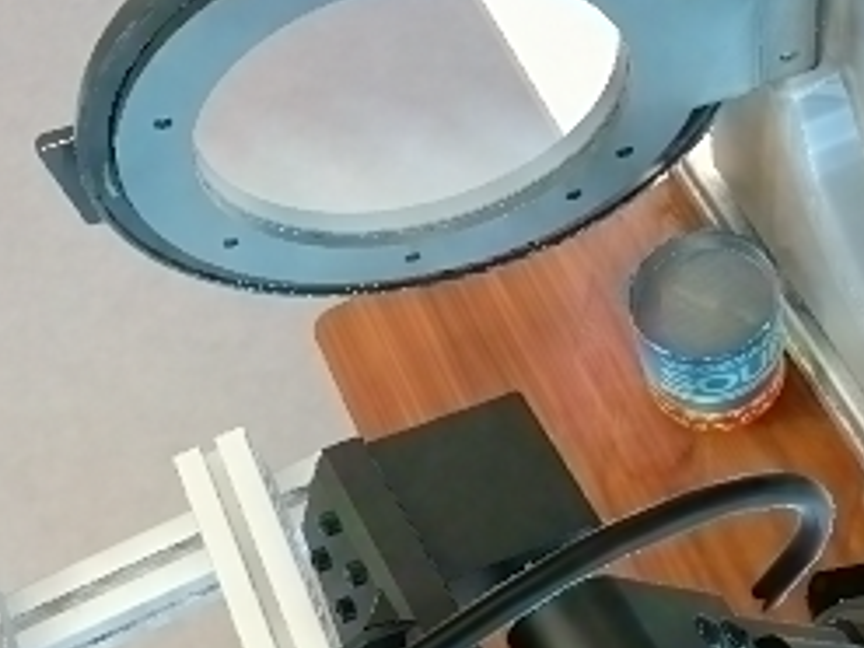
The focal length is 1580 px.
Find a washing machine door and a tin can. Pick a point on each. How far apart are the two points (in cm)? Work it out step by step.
Washing machine door: pixel (473, 110), depth ≈ 61.3 cm
Tin can: pixel (753, 366), depth ≈ 69.0 cm
Difference across the image ≈ 16.9 cm
Depth difference = 69.0 − 61.3 = 7.7 cm
Distance = √(difference across the image² + depth difference²) = √(16.9² + 7.7²) = 18.6 cm
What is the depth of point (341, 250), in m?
0.676
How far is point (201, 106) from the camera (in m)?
0.576
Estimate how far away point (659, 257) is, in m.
0.708
